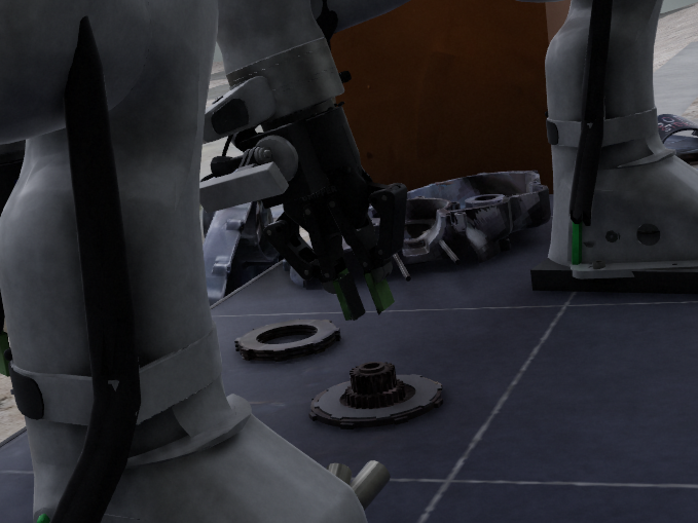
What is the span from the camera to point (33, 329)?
644 mm

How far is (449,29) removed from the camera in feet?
5.95

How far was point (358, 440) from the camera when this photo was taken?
973 millimetres

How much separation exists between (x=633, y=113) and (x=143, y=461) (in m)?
0.79

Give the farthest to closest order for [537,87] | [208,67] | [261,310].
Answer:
[537,87] → [261,310] → [208,67]

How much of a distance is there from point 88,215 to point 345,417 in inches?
17.76

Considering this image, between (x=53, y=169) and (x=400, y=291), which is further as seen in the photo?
(x=400, y=291)

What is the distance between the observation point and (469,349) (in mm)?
1156

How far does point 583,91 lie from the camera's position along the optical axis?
125.3 centimetres

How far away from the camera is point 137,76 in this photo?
2.119 ft

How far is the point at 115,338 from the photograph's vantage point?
61.7 cm

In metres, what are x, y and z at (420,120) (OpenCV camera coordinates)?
(0.107, -0.210, 1.864)

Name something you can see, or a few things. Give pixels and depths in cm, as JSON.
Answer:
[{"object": "single grey clutch ring", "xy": [327, 402], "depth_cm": 104.4}, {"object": "grey engine housing", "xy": [489, 196], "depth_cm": 164.4}, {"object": "clutch plate", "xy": [322, 334], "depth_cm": 122.8}]

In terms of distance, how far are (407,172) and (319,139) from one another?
35.06 inches

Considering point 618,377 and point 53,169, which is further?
point 618,377

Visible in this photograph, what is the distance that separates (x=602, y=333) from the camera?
1151 millimetres

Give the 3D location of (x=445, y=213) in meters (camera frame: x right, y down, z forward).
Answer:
(0.113, -0.056, 1.463)

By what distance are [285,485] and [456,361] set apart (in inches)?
19.24
